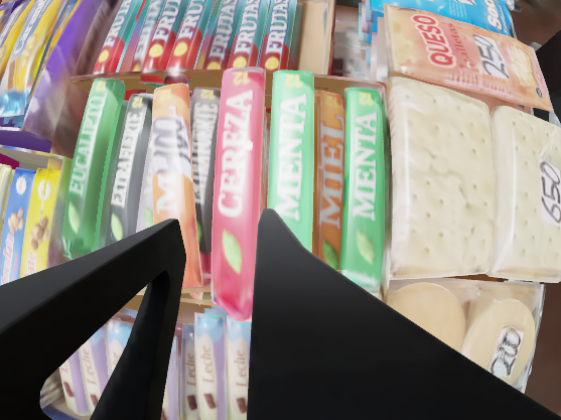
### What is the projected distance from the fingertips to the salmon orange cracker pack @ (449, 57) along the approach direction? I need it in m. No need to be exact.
0.10 m.

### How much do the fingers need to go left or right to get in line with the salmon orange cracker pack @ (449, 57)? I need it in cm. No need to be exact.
Right by 11 cm.

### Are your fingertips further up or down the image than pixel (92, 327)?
Up.

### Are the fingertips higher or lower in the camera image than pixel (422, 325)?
Higher.

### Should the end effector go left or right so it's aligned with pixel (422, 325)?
Right.

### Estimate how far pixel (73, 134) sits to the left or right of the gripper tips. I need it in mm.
Left by 119 mm.

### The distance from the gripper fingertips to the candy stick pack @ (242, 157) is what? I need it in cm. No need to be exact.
4 cm.

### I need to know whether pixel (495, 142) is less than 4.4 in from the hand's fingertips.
No.

